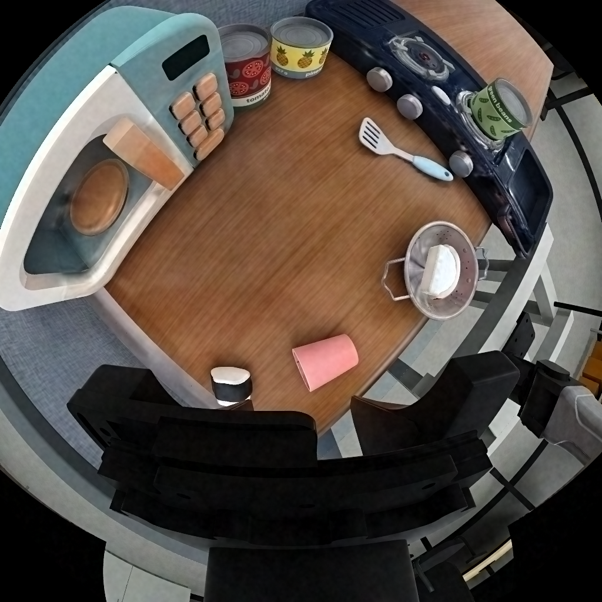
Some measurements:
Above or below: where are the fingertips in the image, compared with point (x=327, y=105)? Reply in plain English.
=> In the image, the fingertips are below point (x=327, y=105).
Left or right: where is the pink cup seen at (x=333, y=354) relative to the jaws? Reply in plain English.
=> The pink cup seen at (x=333, y=354)? right.
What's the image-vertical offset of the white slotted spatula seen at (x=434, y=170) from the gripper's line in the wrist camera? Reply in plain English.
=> Just 16.1 cm up.
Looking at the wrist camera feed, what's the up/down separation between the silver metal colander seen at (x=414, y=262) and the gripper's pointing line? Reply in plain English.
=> 6.0 cm up in the tool frame.
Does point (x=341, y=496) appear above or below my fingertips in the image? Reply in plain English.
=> Point (x=341, y=496) appears below the fingertips in the image.
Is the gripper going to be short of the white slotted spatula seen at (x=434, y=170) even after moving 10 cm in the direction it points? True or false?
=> True
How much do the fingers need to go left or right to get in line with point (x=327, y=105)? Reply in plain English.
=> 3.2 cm to the right, roughly.
